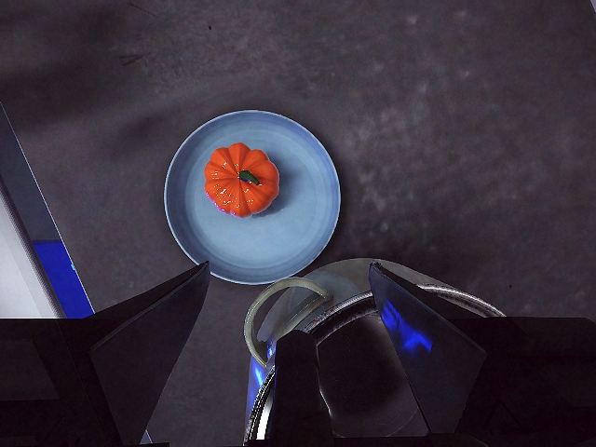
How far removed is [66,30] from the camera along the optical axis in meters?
0.276

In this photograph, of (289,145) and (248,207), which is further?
(289,145)

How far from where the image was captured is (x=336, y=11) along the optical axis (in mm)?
306

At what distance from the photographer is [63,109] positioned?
0.274m

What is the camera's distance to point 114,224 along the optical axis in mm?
276

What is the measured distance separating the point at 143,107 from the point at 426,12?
38.9 centimetres

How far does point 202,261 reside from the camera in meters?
0.265

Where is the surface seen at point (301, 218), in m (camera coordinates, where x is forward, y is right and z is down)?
(0.292, 0.004, -0.006)

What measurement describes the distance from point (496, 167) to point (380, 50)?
0.223 metres

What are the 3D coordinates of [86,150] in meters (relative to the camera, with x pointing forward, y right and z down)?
(0.275, -0.248, -0.086)

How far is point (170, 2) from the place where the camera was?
28.8 centimetres

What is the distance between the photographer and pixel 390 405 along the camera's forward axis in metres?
0.248

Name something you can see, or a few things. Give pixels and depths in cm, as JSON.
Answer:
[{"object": "orange pumpkin", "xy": [227, 186], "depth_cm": 23.1}]

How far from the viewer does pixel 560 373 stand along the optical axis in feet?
0.163

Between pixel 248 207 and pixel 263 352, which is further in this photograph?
pixel 248 207

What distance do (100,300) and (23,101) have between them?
24.5 cm

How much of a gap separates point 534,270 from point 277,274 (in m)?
0.353

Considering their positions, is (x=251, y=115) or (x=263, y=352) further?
(x=251, y=115)
